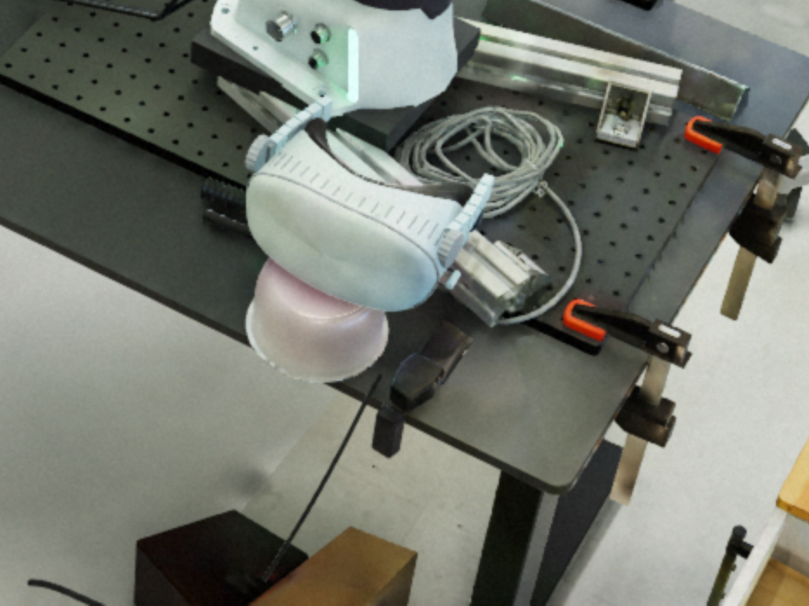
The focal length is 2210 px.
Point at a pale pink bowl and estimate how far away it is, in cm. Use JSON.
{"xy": [307, 328], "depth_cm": 176.7}
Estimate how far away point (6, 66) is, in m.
2.013
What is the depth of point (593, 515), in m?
2.551
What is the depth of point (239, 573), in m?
2.365
